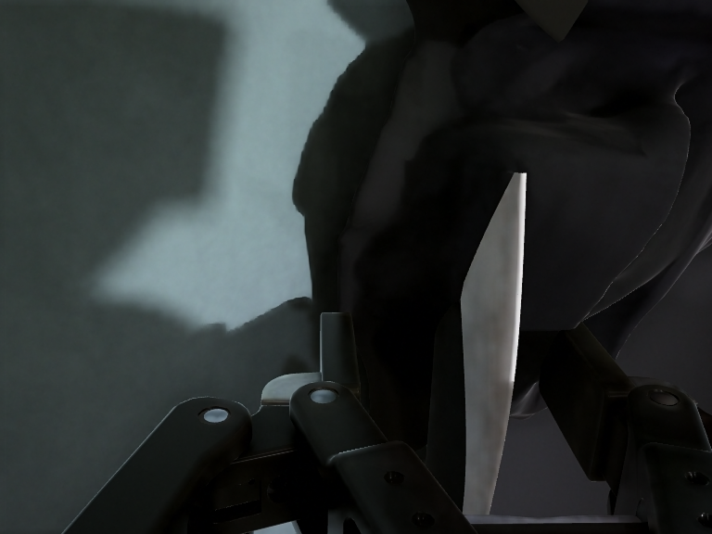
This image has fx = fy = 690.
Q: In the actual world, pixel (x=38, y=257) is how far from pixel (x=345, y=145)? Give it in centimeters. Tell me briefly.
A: Pixel (x=345, y=145) lies at a distance from pixel (x=38, y=257) of about 7.8 centimetres.
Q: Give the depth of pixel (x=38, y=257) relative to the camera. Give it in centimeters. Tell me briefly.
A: From the lens, pixel (x=38, y=257) is about 13.5 centimetres away.
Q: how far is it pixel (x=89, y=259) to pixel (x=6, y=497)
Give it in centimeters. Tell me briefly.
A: The distance from pixel (x=89, y=259) to pixel (x=6, y=497) is 5.2 centimetres.
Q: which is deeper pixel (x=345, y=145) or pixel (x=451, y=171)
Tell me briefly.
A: Checking pixel (x=345, y=145) against pixel (x=451, y=171), the farther from the camera turns out to be pixel (x=345, y=145).
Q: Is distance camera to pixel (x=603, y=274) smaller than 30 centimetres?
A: Yes
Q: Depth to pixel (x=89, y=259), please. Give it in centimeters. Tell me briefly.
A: In this image, the depth of pixel (x=89, y=259) is roughly 14.0 centimetres.
